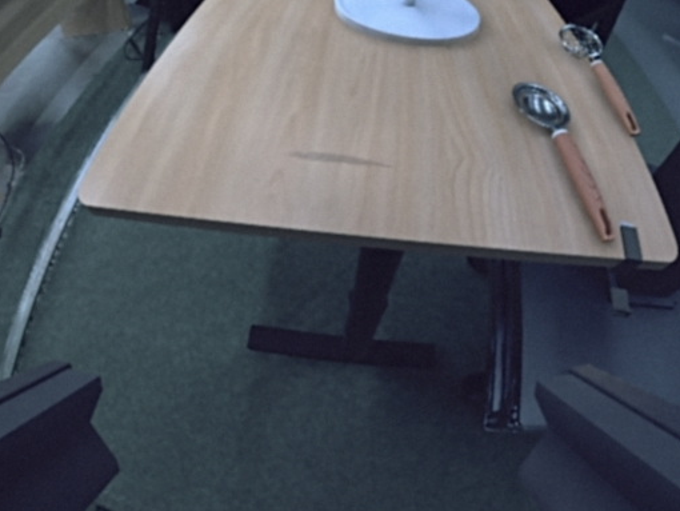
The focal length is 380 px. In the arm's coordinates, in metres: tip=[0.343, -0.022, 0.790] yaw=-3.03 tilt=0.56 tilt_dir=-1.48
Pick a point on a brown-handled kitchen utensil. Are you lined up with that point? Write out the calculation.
Brown-handled kitchen utensil: pixel (600, 211)
Going straight down, the gripper lands at: (326, 438)
Gap right in the image: about 0.244 m
Gap up in the image: about 0.158 m
Image right, in the arm's axes = (cos(yaw), sin(yaw)) = (cos(-3.03), sin(-3.03)) = (-0.994, -0.111)
Image up, in the arm's axes = (-sin(yaw), cos(yaw)) = (0.111, -0.994)
Move = gap right * image right + gap up * image up = 0.244 * (-0.994, -0.111) + 0.158 * (0.111, -0.994) = (-0.225, -0.184) m
Goal = tip + move = (0.343, -0.022) + (-0.225, -0.184) = (0.118, -0.206) m
Length of the move = sqrt((-0.225)^2 + (-0.184)^2) = 0.291 m
Lined up (within 0.02 m)? 0.291 >= 0.02, so no
